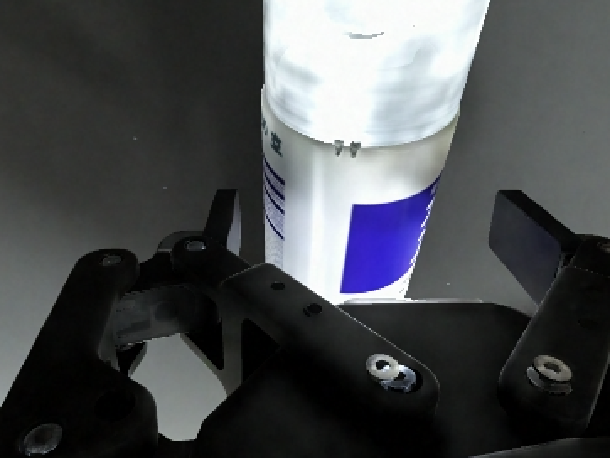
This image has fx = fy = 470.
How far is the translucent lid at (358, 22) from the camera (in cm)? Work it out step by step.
Real size ~ 5.3 cm
Edge pixels: (263, 22), (483, 22)
Size in pixels = 483 - 263 = 220 px
Distance = focal length * real size / size in pixels = 470 * 5.3 / 220 = 11.3 cm
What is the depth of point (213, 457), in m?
0.065
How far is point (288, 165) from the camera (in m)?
0.137
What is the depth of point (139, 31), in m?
0.165
